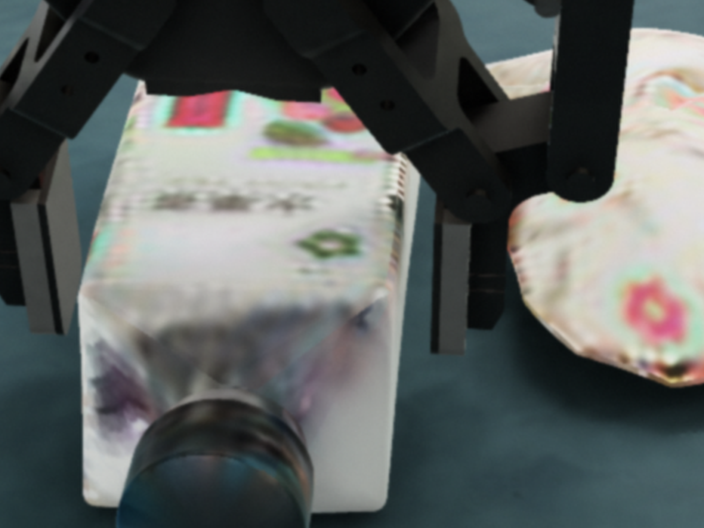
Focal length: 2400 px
The surface at (x=252, y=336) lies at roughly 42 centimeters from the camera.
The surface at (x=545, y=67) lies at roughly 58 centimeters from the camera.
The surface at (x=275, y=332) lies at roughly 42 centimeters from the camera.
The surface at (x=613, y=116) lies at roughly 42 centimeters from the camera.
The surface at (x=209, y=187) lies at roughly 46 centimeters from the camera.
The surface at (x=404, y=181) lies at roughly 46 centimeters from the camera.
The distance between the lens and the surface at (x=113, y=11) is 40 centimeters.
